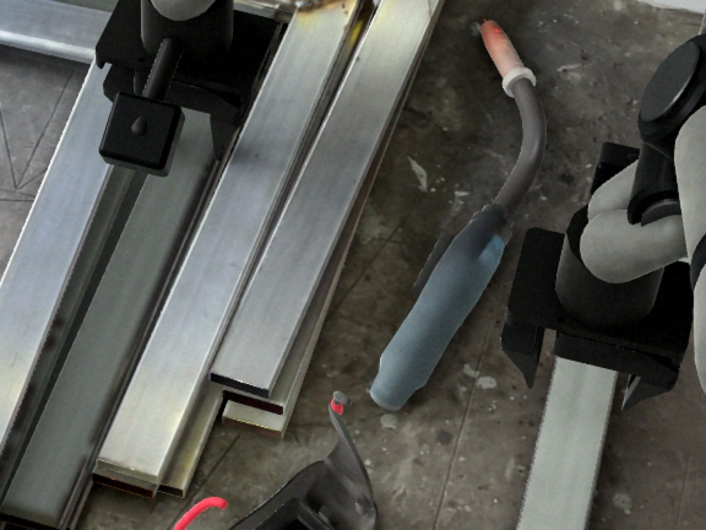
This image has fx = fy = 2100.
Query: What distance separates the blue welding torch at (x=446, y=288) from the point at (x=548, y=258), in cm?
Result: 14
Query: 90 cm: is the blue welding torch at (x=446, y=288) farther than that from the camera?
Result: yes
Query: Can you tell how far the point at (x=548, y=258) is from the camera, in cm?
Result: 120
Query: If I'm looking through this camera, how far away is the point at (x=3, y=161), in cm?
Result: 141
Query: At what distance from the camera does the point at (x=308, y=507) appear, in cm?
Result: 124
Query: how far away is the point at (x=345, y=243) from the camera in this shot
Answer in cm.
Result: 136
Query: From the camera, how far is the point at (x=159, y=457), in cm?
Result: 124
